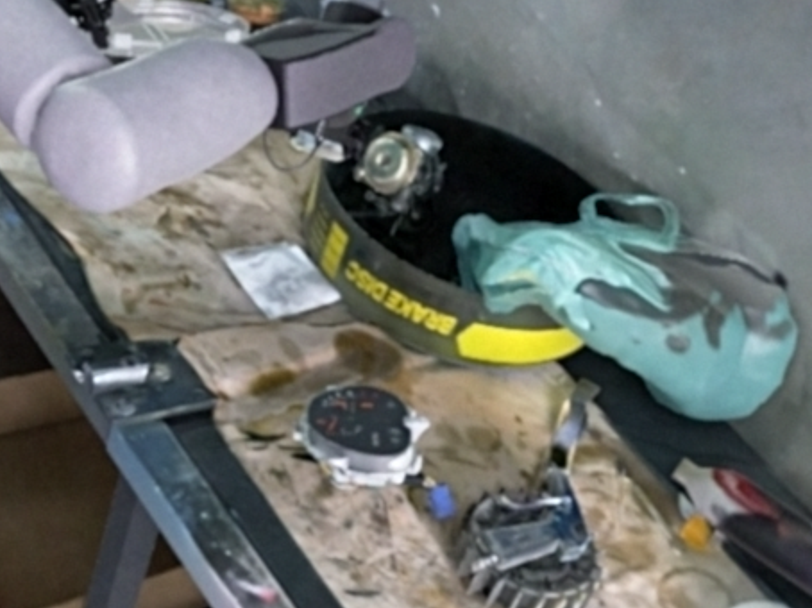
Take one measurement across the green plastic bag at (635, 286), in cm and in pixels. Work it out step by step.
Actual size ≈ 34.6 cm
Opposite edges: (516, 222), (784, 366)
Apparent size = √((784 − 516)² + (366 − 222)²) = 304 px
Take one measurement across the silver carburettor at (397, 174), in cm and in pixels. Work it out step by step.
Actual size ≈ 11.7 cm
Opposite edges: (393, 237), (401, 134)
Apparent size = √((401 − 393)² + (237 − 134)²) = 103 px
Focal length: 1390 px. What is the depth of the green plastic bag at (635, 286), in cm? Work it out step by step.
Depth = focal length × actual size ÷ apparent size = 1390 × 34.6 ÷ 304 = 158.2 cm
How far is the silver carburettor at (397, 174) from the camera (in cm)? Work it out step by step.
Depth = focal length × actual size ÷ apparent size = 1390 × 11.7 ÷ 103 = 157.9 cm
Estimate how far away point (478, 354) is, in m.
1.534
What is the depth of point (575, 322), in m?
1.433
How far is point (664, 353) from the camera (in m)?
1.478
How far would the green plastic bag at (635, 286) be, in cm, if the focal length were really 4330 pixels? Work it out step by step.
Depth = focal length × actual size ÷ apparent size = 4330 × 34.6 ÷ 304 = 492.8 cm
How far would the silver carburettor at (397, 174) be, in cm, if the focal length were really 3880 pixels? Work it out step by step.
Depth = focal length × actual size ÷ apparent size = 3880 × 11.7 ÷ 103 = 440.7 cm
